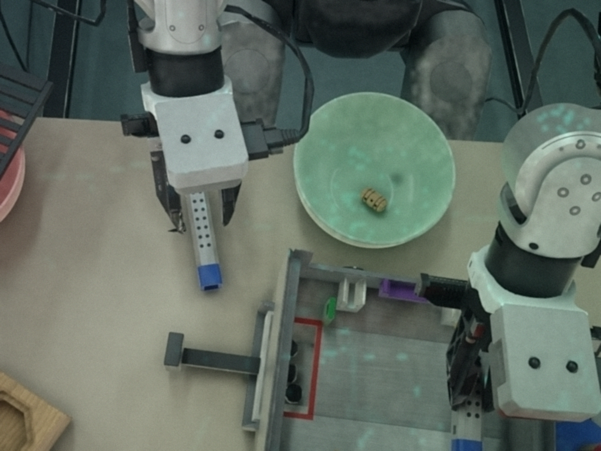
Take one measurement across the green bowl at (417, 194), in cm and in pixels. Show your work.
True size ≈ 12.9 cm
Edge pixels: (293, 170), (455, 170)
Size in pixels = 455 - 293 = 162 px
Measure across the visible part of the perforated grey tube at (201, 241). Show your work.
True size ≈ 1.7 cm
Edge pixels: (193, 243), (215, 239)
Size in pixels = √((215 - 193)² + (243 - 239)²) = 22 px
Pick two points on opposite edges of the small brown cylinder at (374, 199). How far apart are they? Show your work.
True size ≈ 2.4 cm
Edge pixels: (362, 190), (384, 208)
Size in pixels = √((384 - 362)² + (208 - 190)²) = 28 px
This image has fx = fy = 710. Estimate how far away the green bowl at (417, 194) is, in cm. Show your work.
Distance from the camera = focal length × true size / size in pixels = 710 × 12.9 / 162 = 56.5 cm
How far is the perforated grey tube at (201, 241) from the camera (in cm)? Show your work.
Distance from the camera = focal length × true size / size in pixels = 710 × 1.7 / 22 = 54.9 cm
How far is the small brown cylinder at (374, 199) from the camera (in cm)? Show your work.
Distance from the camera = focal length × true size / size in pixels = 710 × 2.4 / 28 = 60.9 cm
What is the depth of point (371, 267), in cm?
59.1
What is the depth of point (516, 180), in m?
0.36
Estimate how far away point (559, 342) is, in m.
0.36
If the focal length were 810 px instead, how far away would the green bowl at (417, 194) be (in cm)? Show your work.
Distance from the camera = focal length × true size / size in pixels = 810 × 12.9 / 162 = 64.5 cm
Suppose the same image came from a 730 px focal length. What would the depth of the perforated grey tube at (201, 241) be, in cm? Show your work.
Distance from the camera = focal length × true size / size in pixels = 730 × 1.7 / 22 = 56.4 cm
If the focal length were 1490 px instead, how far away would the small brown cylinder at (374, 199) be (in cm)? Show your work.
Distance from the camera = focal length × true size / size in pixels = 1490 × 2.4 / 28 = 127.7 cm
